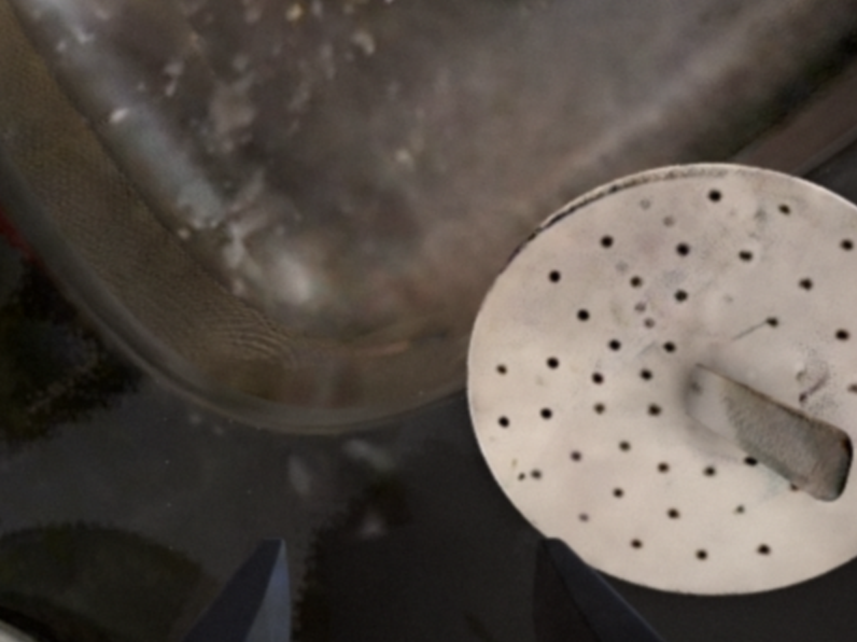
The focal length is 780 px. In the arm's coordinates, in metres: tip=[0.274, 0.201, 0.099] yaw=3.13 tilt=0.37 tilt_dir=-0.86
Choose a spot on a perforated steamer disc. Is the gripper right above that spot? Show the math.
Perforated steamer disc: at (676, 305)
Where the gripper would land: (503, 351)
Gap right in the picture ~ 0.045 m
Gap up in the picture ~ 0.015 m
Picture right, in the arm's axes = (cos(yaw), sin(yaw)) = (cos(3.13), sin(3.13)) = (-1.000, 0.012)
Picture up, in the arm's axes = (-sin(yaw), cos(yaw)) = (-0.012, -1.000)
Move = gap right * picture right + gap up * picture up = 0.045 * (-1.000, 0.012) + 0.015 * (-0.012, -1.000) = (-0.045, -0.014) m
Goal = tip + move = (0.274, 0.201) + (-0.045, -0.014) = (0.229, 0.187) m
Length of the move = sqrt((-0.045)**2 + (-0.014)**2) = 0.047 m
Lined up (within 0.02 m)? 0.047 >= 0.02, so no
